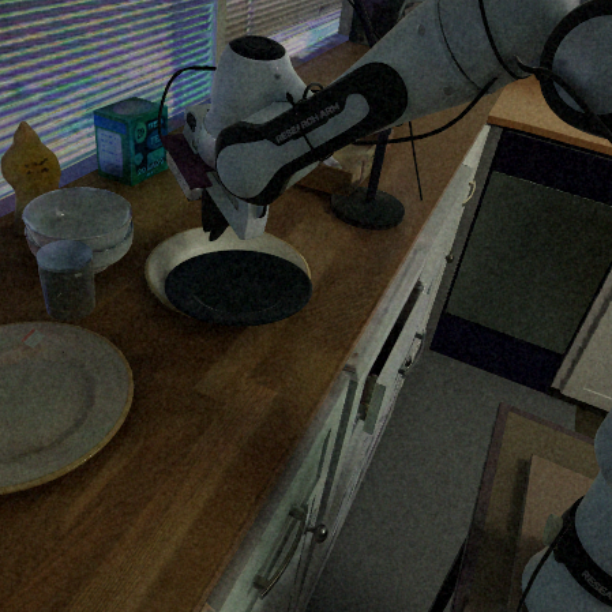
The distance from the camera to the dark plate seen at x=286, y=286 is 91.9 centimeters.
The distance from the camera to the closed drawer seen at x=243, y=571 is 63.6 centimeters.
The distance from the camera to the spot at x=367, y=269 is 103.8 centimeters.
The distance from the camera to the spot at x=211, y=116 is 76.3 centimeters.
The distance from the camera to the spot at x=477, y=201 is 196.1 centimeters.
The distance from the camera to the spot at x=562, y=449 is 96.3 centimeters.
